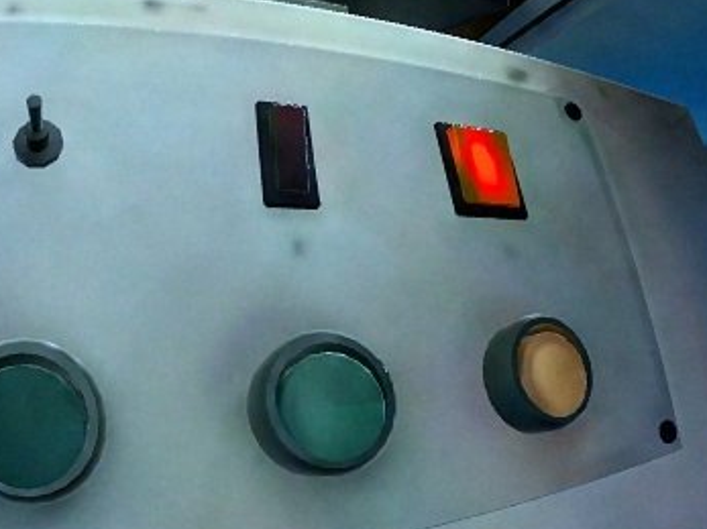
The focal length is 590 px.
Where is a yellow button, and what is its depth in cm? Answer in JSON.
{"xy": [553, 365], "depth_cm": 14.1}
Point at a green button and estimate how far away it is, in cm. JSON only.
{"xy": [29, 452], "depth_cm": 8.5}
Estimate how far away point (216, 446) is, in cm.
11.0
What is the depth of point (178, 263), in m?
0.121
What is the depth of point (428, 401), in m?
0.134
